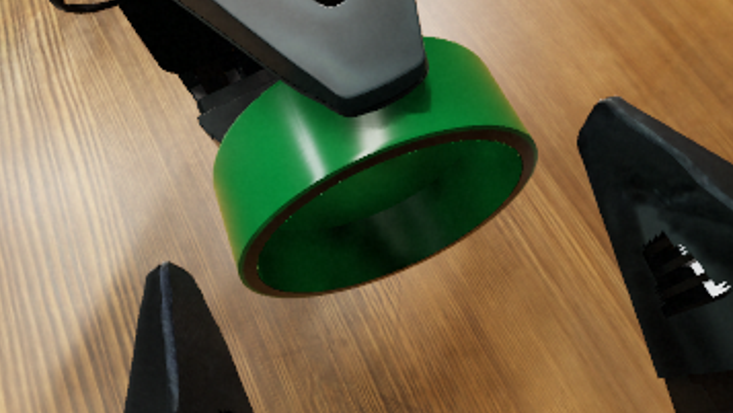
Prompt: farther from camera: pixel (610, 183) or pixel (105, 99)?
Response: Pixel (105, 99) is the farther one.

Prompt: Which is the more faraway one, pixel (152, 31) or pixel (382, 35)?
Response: It's pixel (152, 31).

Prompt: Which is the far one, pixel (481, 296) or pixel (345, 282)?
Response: Pixel (481, 296) lies farther out.

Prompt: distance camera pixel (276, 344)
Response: The camera is 270 millimetres from pixel (276, 344).

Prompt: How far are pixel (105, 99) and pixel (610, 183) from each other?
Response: Best guess: 367 millimetres.

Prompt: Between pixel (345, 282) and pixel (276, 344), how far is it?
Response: It's about 172 millimetres.

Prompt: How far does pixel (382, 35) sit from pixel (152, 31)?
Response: 86 millimetres or so.

